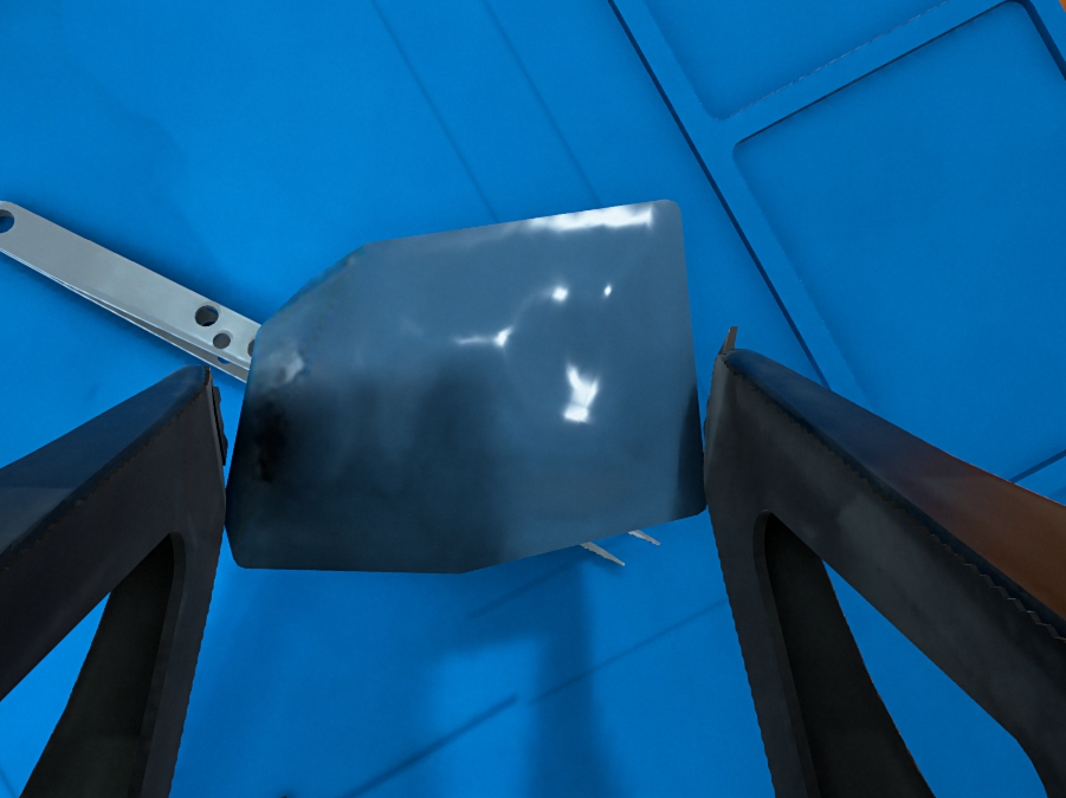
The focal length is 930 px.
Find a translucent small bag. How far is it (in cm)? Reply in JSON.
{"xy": [473, 362], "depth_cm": 10.1}
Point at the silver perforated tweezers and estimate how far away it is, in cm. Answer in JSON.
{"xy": [81, 268], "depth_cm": 16.7}
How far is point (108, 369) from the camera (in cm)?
17.3
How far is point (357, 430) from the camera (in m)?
0.102
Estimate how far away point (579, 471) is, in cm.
10.2
